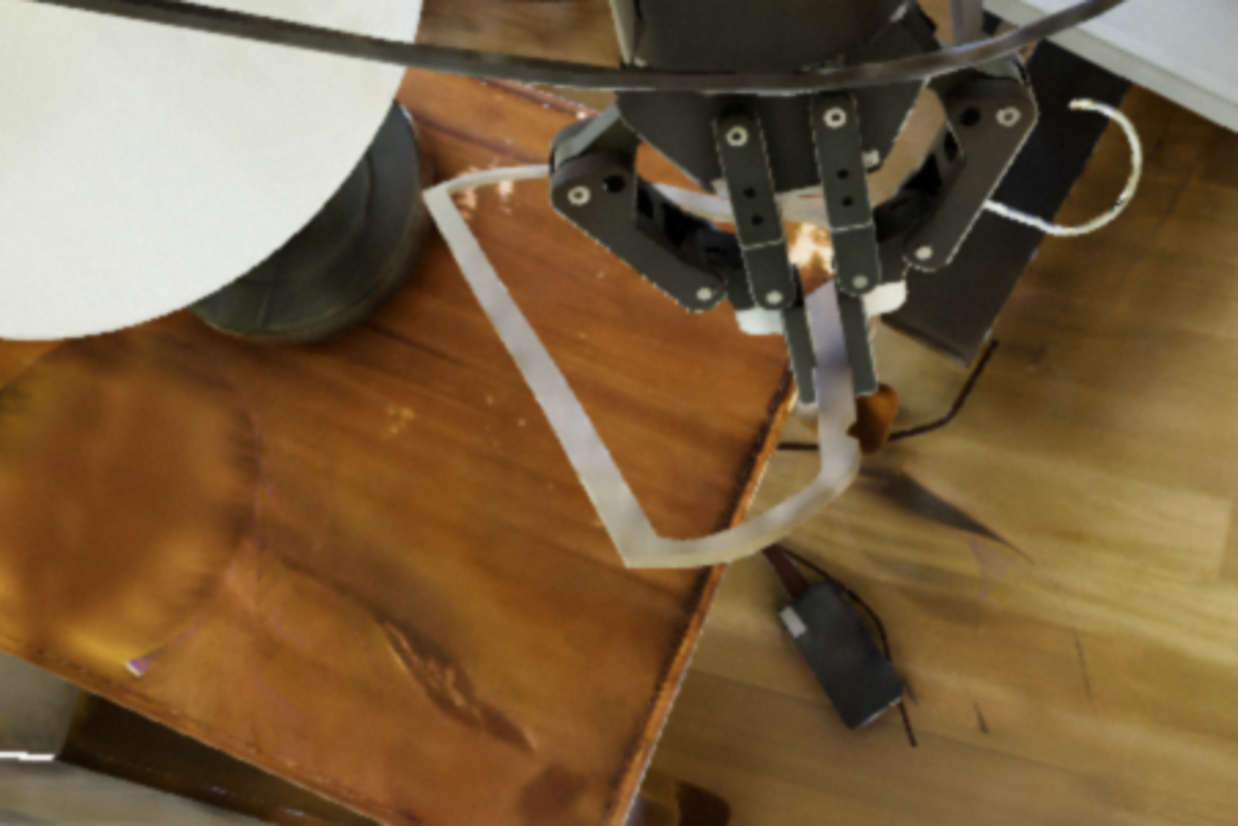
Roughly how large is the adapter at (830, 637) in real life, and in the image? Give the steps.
Physical span ≈ 9.9 cm
Opposite edges: (801, 592), (878, 712)
Span in the image = √((878 − 801)² + (712 − 592)²) = 143 px
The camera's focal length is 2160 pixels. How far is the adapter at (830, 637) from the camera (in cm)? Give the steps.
Depth = focal length × physical span ÷ span in the image = 2160 × 9.9 ÷ 143 = 149.5 cm
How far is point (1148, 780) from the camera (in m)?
1.493
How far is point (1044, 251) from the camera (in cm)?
158.1
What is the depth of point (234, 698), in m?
1.069
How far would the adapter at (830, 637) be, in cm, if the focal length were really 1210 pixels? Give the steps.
Depth = focal length × physical span ÷ span in the image = 1210 × 9.9 ÷ 143 = 83.8 cm
